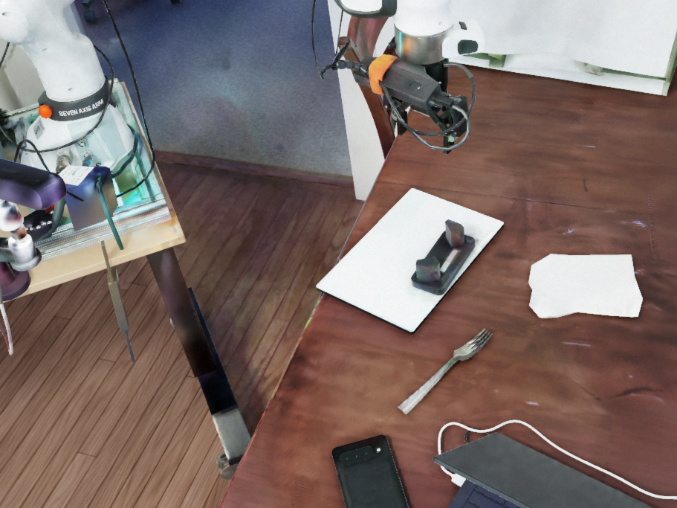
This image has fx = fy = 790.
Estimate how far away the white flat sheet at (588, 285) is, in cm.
126.5
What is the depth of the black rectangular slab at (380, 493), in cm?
106.7
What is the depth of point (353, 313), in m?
1.314
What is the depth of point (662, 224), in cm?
139.0
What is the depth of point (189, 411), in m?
2.148
